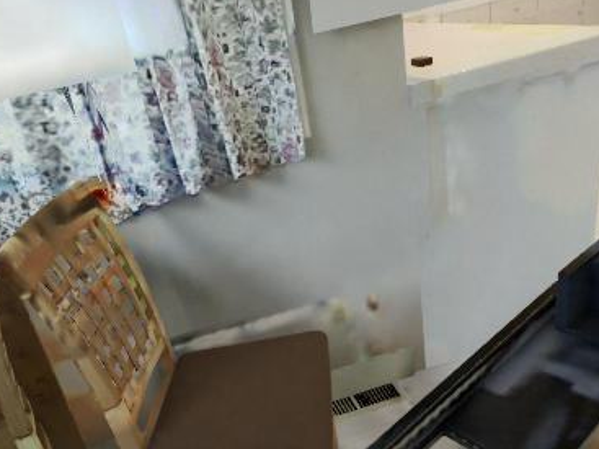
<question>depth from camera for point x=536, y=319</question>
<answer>36.6 centimetres</answer>
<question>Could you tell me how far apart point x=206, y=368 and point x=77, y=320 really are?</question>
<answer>39.9 centimetres</answer>
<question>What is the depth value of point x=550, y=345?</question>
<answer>35.1 centimetres</answer>
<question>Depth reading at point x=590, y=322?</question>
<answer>35.5 centimetres</answer>
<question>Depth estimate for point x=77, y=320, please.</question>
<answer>97.3 centimetres</answer>
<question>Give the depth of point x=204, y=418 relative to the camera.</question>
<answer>111.1 centimetres</answer>
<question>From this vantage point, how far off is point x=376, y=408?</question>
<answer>165.5 centimetres</answer>
